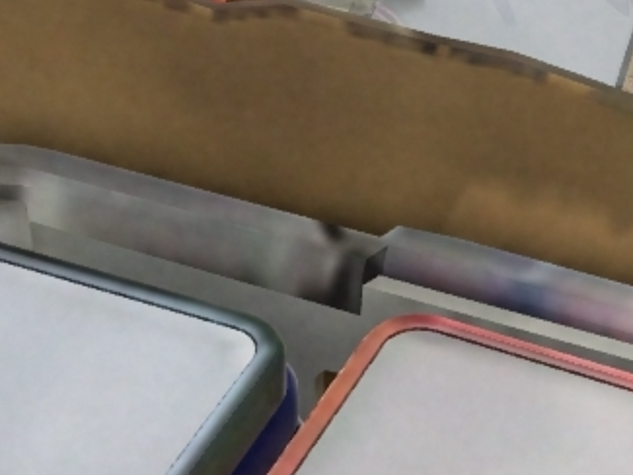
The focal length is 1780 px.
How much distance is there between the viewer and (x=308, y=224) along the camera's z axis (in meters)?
0.334

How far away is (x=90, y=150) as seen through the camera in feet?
1.151

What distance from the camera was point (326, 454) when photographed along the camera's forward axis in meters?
0.281

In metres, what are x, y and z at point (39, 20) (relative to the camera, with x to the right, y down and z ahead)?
(-0.051, -0.040, 0.325)

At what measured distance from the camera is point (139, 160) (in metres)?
0.347

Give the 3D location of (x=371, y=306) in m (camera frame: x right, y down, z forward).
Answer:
(0.010, 0.013, 0.330)

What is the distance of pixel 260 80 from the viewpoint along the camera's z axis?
31.7 centimetres

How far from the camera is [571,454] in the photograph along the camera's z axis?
281mm

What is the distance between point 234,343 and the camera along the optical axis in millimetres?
299

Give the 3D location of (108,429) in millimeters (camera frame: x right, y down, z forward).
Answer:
(-33, 30, 283)

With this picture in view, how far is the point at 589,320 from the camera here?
317 millimetres

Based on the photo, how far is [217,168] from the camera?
13.37 inches
